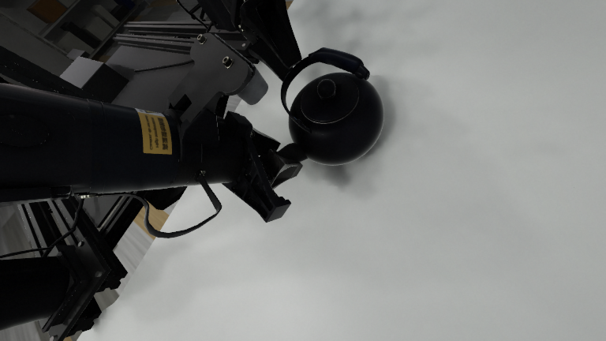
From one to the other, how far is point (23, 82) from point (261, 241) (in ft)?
1.24

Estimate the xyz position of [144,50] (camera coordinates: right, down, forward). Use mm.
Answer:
(-593, -448, 660)

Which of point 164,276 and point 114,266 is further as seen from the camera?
point 114,266

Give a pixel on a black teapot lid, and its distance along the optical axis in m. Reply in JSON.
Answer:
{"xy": [336, 97], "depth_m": 0.211}

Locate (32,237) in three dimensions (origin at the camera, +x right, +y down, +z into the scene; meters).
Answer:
(-0.626, 0.154, 0.408)

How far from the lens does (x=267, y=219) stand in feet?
0.48

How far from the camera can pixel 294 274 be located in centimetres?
24.2

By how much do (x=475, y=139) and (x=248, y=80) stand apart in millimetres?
291

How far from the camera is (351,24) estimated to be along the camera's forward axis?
0.38 meters

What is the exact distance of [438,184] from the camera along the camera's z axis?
229 mm

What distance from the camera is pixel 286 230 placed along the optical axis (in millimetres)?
268

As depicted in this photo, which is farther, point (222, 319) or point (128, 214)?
point (128, 214)

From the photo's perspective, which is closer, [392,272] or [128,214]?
[392,272]

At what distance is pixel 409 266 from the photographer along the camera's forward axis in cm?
20.8

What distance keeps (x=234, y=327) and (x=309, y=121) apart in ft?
0.97

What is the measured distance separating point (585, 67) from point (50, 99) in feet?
1.68

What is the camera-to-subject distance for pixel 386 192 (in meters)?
0.24

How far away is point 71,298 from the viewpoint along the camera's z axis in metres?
0.28
